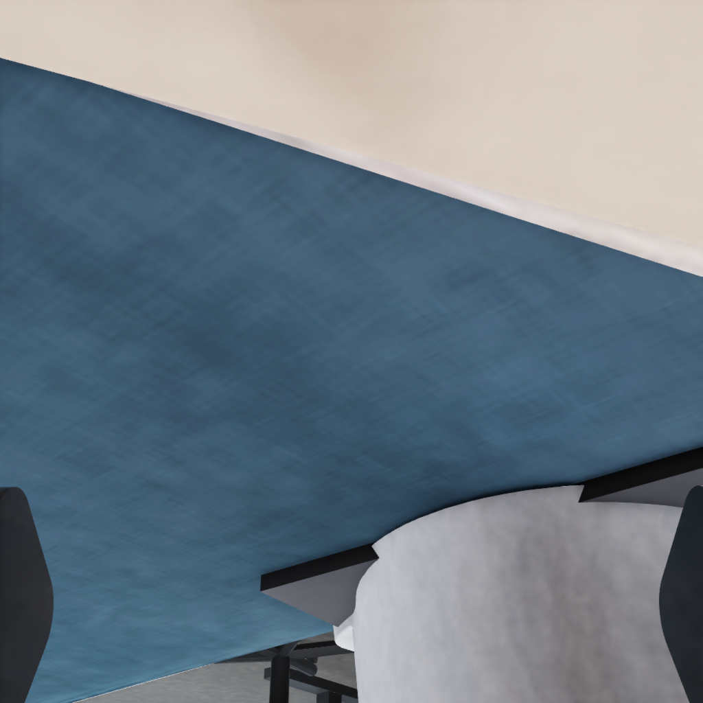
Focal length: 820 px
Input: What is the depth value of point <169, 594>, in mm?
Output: 312
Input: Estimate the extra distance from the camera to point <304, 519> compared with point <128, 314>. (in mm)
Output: 82
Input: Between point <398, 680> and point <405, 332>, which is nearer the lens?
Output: point <405, 332>
